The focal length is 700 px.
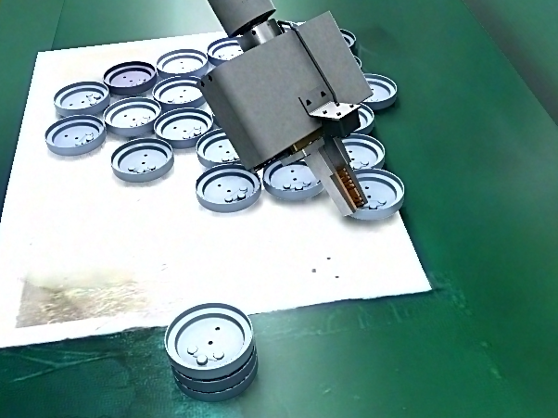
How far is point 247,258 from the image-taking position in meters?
0.618

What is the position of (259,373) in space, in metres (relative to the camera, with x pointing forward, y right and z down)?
(0.521, -0.014, 0.124)

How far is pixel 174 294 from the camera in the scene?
0.589 m

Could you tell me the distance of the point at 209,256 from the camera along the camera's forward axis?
623 millimetres

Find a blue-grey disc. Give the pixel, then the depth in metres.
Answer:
(199,334), 0.515 metres

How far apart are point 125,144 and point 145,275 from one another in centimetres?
19.1

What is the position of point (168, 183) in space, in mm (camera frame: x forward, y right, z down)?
(711, -111, -25)

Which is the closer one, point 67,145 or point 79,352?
point 79,352

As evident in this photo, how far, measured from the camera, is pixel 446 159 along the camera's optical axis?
714 millimetres

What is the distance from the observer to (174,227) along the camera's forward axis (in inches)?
25.85

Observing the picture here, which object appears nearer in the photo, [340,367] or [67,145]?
[340,367]

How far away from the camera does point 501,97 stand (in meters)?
0.799

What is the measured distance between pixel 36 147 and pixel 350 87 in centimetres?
36.3

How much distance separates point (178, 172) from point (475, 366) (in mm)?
362

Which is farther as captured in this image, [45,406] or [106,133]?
[106,133]

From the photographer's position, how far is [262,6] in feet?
1.928

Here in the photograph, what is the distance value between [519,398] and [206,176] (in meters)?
0.364

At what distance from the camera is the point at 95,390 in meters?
0.519
